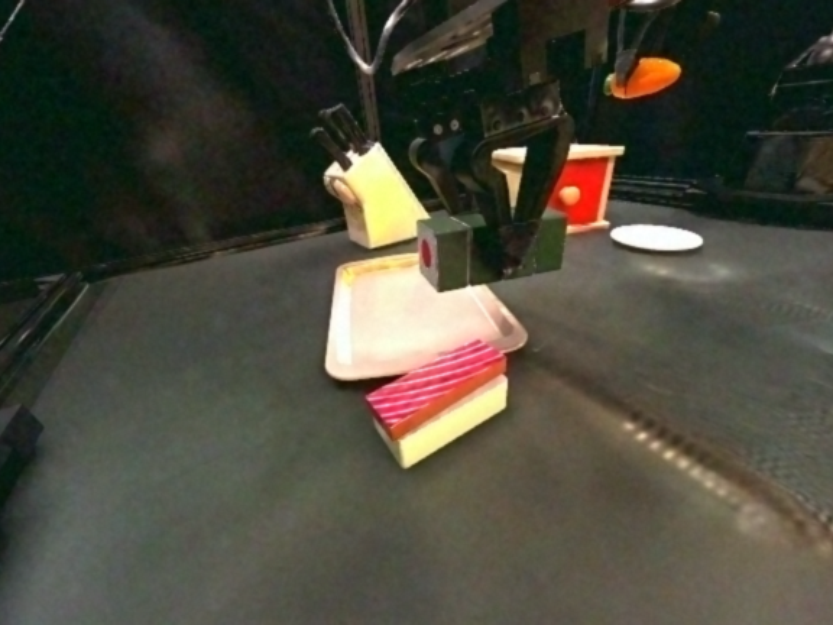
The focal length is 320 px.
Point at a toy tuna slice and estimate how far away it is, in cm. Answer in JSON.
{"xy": [459, 372], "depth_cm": 16.9}
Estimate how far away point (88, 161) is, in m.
0.39
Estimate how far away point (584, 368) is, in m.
0.21
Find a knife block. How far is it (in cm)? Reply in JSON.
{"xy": [396, 220], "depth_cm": 45.8}
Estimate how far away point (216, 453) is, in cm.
17.4
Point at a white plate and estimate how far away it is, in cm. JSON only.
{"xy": [647, 240], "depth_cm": 41.6}
